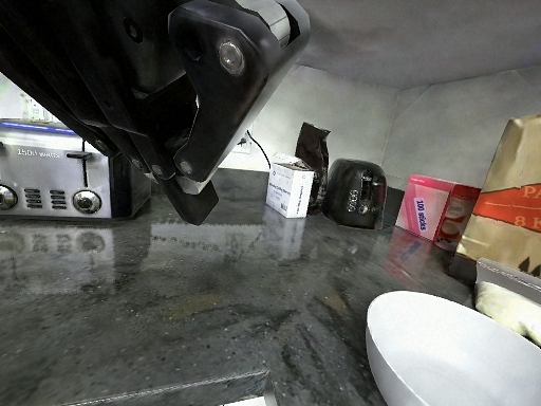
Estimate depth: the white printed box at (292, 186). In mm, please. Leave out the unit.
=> 674
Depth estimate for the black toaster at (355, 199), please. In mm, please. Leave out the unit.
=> 666
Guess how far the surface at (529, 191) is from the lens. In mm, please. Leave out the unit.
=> 382
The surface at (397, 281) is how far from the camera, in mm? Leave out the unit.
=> 439
